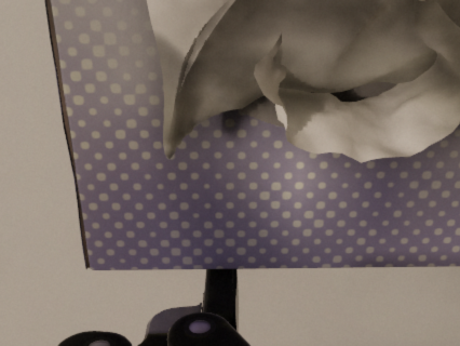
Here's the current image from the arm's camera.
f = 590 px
[request] Say how the jaws should travel, in their own frame, to arrive at the point at [26, 142].
[reply] Left: 12.5 cm / up: 1.1 cm / forward: 11.0 cm
[request] Say how the jaws should travel, in their own frame, to arrive at the point at [415, 336].
[reply] Right: 6.9 cm / down: 10.8 cm / forward: 13.7 cm
[request] In the left-right direction, how far is the point at [12, 183] from the fingers?
[reply] Left: 13.5 cm
[request] Robot self-check: advance 20 cm in gripper direction; still short of the point at [12, 183]?
[reply] No
